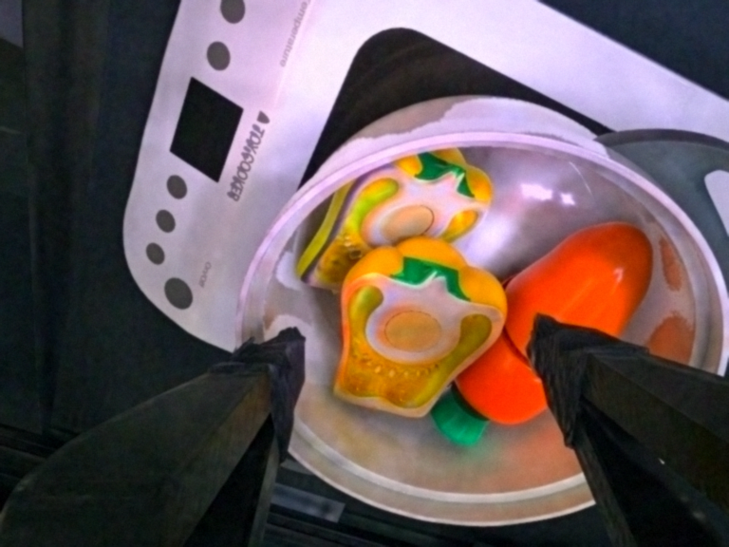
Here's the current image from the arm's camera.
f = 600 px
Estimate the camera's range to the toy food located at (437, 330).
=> 16.9 cm
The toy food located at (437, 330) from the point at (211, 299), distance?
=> 9.2 cm
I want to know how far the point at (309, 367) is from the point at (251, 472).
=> 7.2 cm
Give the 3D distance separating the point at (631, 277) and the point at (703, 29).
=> 9.0 cm
